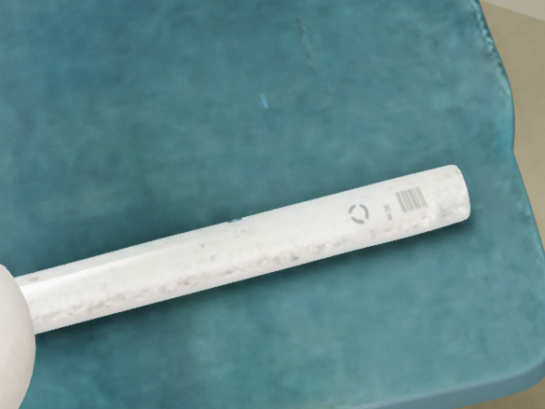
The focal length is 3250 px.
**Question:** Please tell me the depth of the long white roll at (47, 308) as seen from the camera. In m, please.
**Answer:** 2.00 m.

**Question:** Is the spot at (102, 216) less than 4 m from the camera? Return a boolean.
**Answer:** True

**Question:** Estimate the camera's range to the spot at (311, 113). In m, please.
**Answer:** 2.13 m.

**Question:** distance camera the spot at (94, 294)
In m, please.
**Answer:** 2.01 m.

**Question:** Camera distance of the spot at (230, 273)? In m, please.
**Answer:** 2.03 m.

